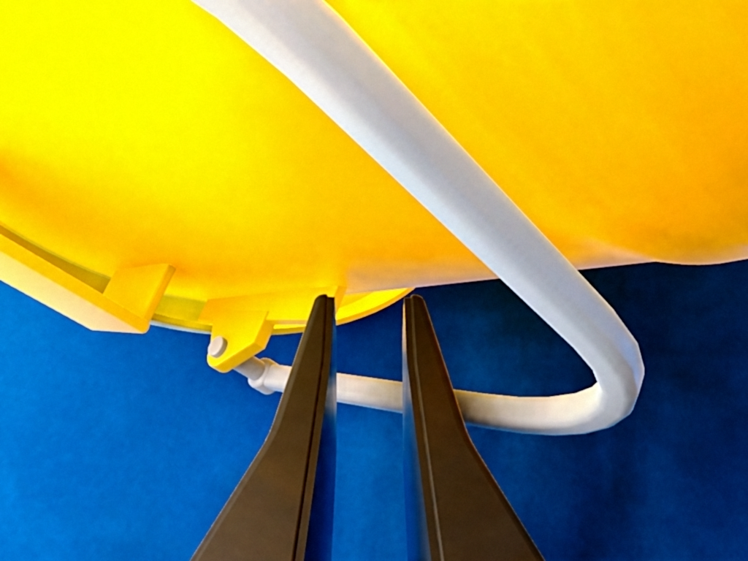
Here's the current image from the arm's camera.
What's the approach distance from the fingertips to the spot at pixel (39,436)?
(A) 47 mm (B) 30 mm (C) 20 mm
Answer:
B
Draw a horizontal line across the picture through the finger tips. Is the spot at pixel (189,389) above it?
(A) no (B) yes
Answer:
A
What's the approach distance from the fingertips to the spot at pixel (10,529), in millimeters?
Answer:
11 mm
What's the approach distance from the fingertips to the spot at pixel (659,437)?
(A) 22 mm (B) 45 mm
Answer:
B
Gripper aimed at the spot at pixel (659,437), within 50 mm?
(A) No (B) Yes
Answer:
A
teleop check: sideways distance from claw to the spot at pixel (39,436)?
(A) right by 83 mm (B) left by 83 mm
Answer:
B
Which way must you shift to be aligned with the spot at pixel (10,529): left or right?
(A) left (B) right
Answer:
A
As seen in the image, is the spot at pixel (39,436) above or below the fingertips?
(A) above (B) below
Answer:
B
